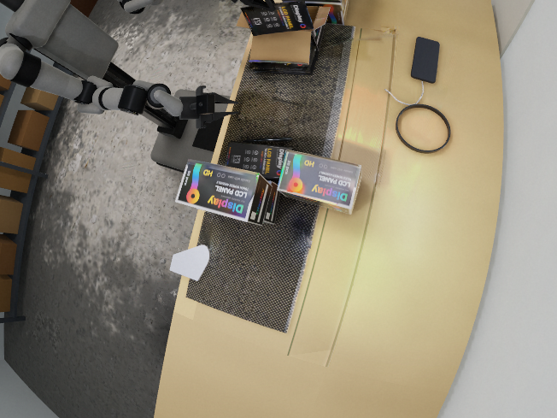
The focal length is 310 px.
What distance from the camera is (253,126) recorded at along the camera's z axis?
2.806 ft

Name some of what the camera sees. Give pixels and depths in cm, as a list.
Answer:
- dark grey smartphone (426,60): 74.5 cm
- checkered mat (232,276): 81.2 cm
- black packet (289,22): 69.2 cm
- box (232,193): 62.3 cm

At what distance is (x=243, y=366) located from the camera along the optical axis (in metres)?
0.774

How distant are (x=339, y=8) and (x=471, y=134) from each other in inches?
20.52

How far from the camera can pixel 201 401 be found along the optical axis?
78.8 centimetres

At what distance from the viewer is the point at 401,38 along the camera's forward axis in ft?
2.562

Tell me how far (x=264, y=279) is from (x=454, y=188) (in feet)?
1.816

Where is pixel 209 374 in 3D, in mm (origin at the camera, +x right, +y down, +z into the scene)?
(-196, 489, 793)

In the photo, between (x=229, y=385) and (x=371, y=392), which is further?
(x=229, y=385)

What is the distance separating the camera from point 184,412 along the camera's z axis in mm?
795

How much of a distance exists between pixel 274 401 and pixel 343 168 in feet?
2.125

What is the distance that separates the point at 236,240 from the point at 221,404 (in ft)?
1.649

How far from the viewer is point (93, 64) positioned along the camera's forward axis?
814 mm

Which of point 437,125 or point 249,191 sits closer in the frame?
point 249,191

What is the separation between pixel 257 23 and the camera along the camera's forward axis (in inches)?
28.50

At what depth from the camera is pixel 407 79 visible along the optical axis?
764 mm

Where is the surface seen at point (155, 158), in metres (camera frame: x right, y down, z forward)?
(-0.711, -0.290, 1.648)

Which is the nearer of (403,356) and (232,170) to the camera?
(232,170)
